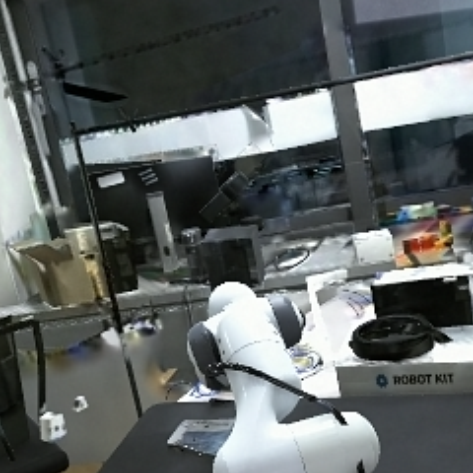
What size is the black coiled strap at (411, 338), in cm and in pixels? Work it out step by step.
True size ≈ 26.5 cm
Edges: (351, 338), (450, 338)
Size in pixels = 450 - 351 = 99 px
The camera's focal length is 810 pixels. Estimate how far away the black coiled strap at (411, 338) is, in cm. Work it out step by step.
Distance = focal length · true size / size in pixels = 810 · 26.5 / 99 = 216.8 cm
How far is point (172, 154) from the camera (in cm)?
366.9
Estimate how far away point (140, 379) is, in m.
3.54
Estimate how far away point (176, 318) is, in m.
3.40
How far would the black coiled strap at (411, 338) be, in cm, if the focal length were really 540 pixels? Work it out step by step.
Distance = focal length · true size / size in pixels = 540 · 26.5 / 99 = 144.5 cm
